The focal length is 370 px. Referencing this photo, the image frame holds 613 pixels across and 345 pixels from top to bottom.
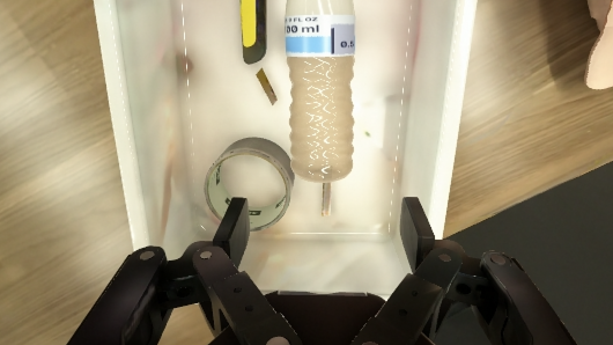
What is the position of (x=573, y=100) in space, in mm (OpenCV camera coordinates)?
(269, -73, 362)

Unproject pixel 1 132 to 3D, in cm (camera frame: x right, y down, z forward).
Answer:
(-32.0, -4.2, 40.4)

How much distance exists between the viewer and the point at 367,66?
358 mm

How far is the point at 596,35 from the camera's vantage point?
1.114 feet

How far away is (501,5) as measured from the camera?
33.5cm

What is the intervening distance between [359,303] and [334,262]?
0.27 m

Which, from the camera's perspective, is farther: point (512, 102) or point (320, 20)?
point (512, 102)

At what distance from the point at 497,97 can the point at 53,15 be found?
440 millimetres

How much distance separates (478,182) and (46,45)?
0.46 m

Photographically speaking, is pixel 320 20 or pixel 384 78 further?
pixel 384 78

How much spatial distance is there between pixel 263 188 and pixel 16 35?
280 mm

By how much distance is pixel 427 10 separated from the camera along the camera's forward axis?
0.31m

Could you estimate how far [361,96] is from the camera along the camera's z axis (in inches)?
14.52

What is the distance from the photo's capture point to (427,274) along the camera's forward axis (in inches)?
5.09

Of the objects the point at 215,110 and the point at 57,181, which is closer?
the point at 215,110

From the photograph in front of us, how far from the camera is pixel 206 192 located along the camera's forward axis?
1.185 ft

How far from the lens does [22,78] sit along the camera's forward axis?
0.38 meters
